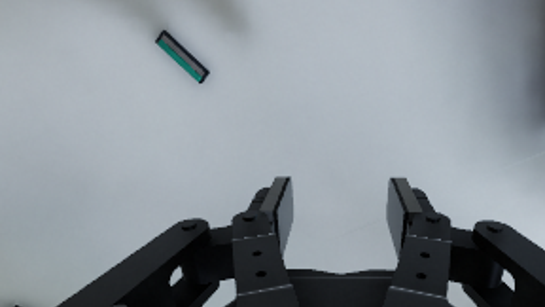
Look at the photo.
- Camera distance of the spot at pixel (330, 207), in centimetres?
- Approximately 29.0 centimetres
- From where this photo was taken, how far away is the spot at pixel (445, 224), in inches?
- Approximately 4.0 inches
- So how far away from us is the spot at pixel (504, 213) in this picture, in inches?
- Approximately 10.2 inches
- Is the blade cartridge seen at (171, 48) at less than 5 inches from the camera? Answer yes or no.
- No
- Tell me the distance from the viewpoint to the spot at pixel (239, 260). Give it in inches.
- Approximately 3.4 inches
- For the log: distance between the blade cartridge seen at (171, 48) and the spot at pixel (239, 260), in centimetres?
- Approximately 21.9 centimetres
